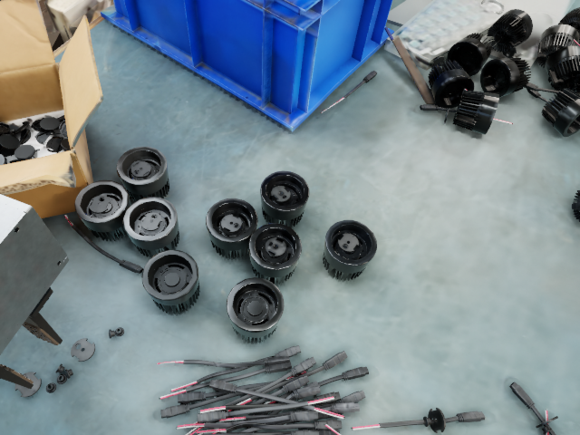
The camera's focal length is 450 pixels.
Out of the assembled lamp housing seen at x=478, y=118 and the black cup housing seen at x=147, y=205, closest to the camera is the black cup housing.
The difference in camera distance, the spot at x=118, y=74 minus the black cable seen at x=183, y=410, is 10.0 in.
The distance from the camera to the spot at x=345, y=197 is 24.3 in.
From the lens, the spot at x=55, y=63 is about 22.7 in away.
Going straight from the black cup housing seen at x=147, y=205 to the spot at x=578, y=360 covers 20.9 in.
